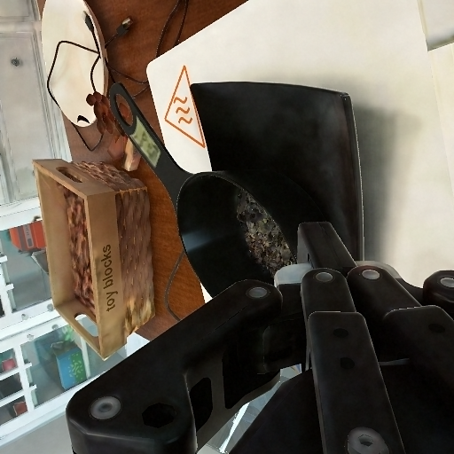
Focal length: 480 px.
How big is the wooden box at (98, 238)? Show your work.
Actual size: about 33.1 cm
Edges: (87, 162), (115, 352)
Size in pixels = sqrt((115 - 87)^2 + (352 - 162)^2) = 192 px
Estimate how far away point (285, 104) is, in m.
0.23
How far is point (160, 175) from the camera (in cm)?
26.7
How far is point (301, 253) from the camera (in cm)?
16.2
